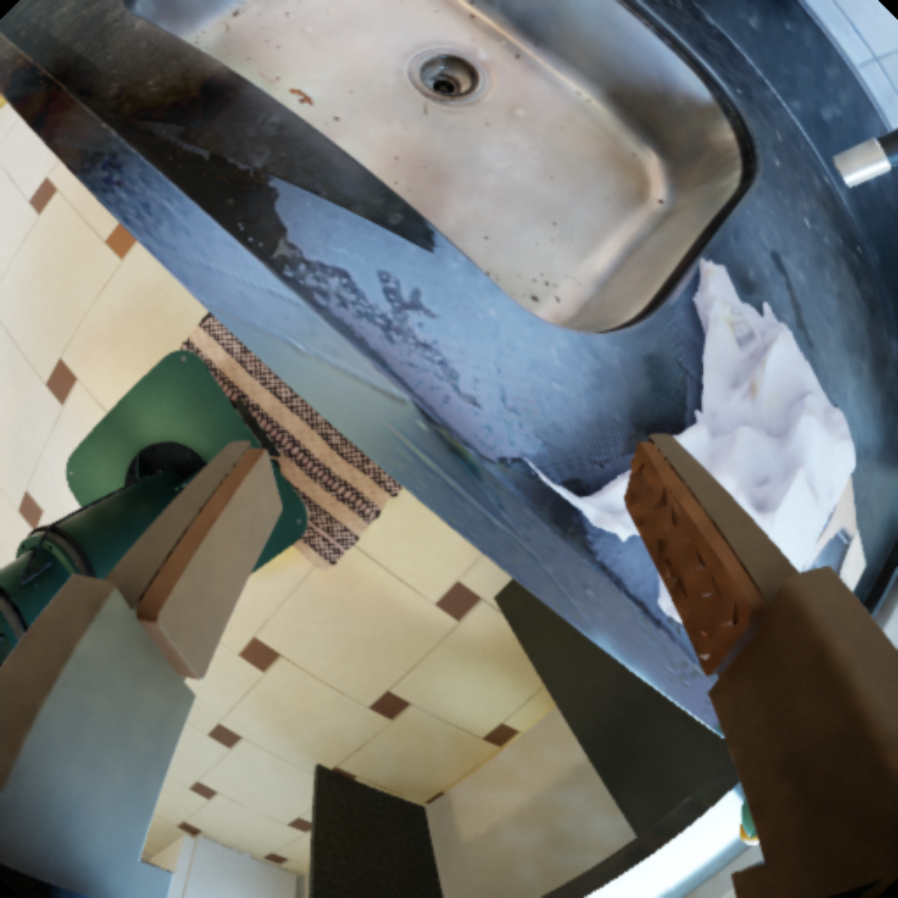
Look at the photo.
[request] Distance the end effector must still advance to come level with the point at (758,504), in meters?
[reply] Still 0.139 m.
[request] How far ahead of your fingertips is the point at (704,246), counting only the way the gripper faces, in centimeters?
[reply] About 25.5 cm, forward only.
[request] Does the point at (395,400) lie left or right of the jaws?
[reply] Going by the photo, left.
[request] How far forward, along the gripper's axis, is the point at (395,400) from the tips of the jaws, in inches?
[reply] The point at (395,400): 5.6 in.
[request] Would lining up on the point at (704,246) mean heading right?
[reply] Yes.
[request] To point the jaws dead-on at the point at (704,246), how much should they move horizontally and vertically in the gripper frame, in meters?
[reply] To line the gripper up with the point at (704,246) in its own frame, it should move 0.196 m right and 0.044 m up.
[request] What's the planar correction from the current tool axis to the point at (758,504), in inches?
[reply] Move the gripper 8.4 in right and 4.5 in down.
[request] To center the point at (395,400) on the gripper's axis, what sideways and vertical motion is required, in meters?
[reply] To line the gripper up with the point at (395,400) in its own frame, it should move 0.028 m left and 0.046 m down.
